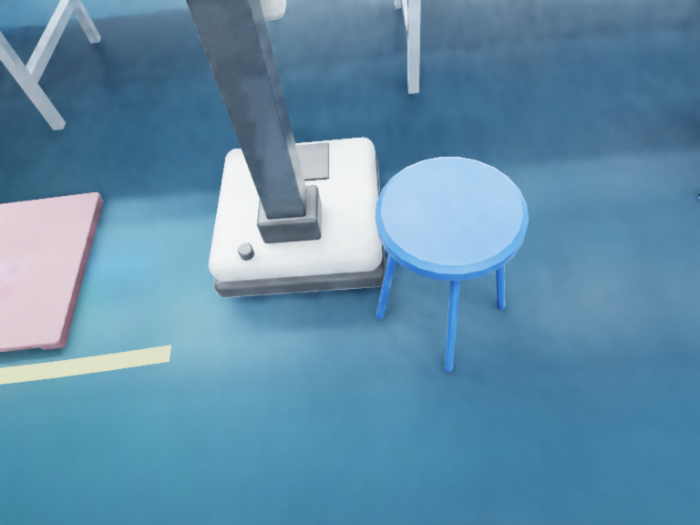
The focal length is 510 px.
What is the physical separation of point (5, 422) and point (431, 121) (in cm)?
163.3

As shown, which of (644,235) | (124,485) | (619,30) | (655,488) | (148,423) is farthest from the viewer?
(619,30)

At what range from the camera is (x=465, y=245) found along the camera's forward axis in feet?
3.28

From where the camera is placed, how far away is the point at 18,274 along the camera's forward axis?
63.11 inches

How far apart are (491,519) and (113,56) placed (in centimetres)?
236.5

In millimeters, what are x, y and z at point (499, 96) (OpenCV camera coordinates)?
(563, -625, 1910)

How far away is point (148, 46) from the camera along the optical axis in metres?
2.33

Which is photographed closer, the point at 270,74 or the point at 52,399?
the point at 270,74

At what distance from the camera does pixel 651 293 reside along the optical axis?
4.600 feet

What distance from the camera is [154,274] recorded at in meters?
1.60

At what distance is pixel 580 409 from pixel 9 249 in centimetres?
177.8

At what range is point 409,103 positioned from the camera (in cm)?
193.7

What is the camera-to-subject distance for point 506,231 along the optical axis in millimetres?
1010

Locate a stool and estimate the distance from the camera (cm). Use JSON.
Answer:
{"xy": [427, 212], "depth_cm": 105.5}

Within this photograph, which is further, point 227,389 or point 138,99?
point 138,99

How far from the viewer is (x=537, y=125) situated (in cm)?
180.5

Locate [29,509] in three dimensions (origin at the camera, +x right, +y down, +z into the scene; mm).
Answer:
(-784, 603, 1245)

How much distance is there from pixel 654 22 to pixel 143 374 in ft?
7.60
